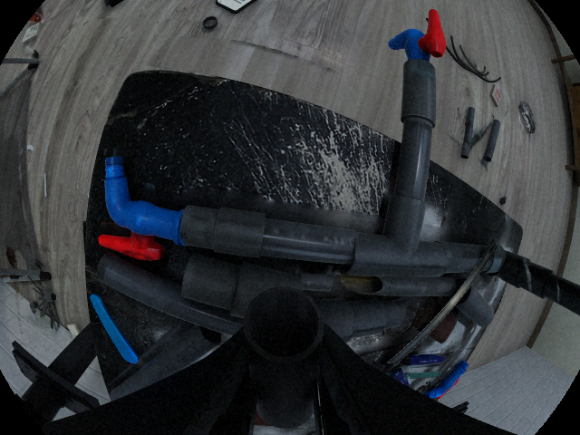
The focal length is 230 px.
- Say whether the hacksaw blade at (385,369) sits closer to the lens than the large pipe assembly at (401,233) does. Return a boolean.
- False
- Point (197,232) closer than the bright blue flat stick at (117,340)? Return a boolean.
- True
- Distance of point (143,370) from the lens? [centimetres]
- Relative to the camera, point (143,370) sits at a depth of 16.0 centimetres.
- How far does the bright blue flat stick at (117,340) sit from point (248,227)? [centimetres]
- The direct distance between point (248,227) and the bright blue flat stick at (117,340) works out to 20.2 centimetres.
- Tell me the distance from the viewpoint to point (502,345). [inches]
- Looking through the camera, point (502,345) is about 30.2 inches away.
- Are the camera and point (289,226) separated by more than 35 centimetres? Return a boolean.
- False
